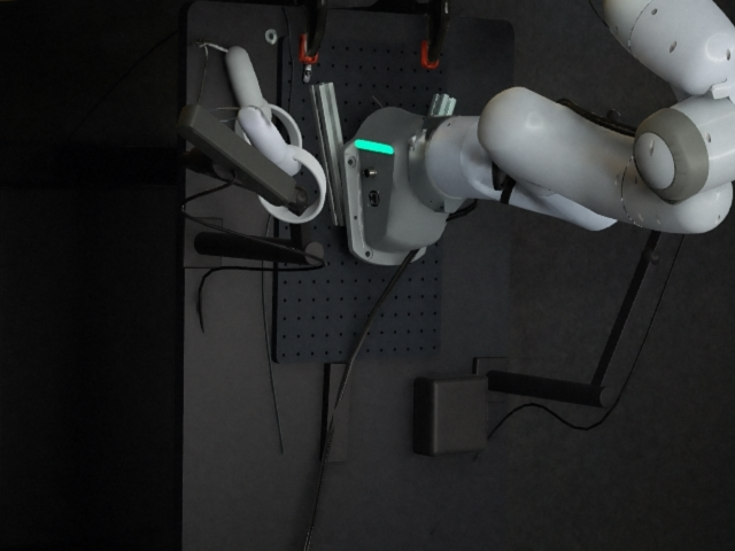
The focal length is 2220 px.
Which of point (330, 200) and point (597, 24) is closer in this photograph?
point (330, 200)

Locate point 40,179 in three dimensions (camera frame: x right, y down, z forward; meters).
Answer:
(-0.548, -0.161, 3.722)

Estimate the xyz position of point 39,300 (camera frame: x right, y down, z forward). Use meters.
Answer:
(-0.536, 0.040, 3.629)

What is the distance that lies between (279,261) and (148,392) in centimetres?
97.8

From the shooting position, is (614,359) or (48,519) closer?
(614,359)

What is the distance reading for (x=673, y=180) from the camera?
254.0 cm

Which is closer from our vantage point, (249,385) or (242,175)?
(242,175)

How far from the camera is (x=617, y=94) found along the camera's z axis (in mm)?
4700

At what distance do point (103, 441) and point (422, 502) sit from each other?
680mm

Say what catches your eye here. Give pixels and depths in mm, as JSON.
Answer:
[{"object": "controller", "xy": [239, 56], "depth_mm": 2994}]

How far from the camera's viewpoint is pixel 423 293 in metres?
3.25

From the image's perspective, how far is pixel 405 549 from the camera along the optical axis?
3.28 metres

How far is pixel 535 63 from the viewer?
4.55m

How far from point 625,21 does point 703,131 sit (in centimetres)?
16.7

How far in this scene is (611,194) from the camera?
2724 millimetres

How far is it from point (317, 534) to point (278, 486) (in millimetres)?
104

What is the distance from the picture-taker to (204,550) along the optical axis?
3.04 metres

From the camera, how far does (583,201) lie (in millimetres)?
2780
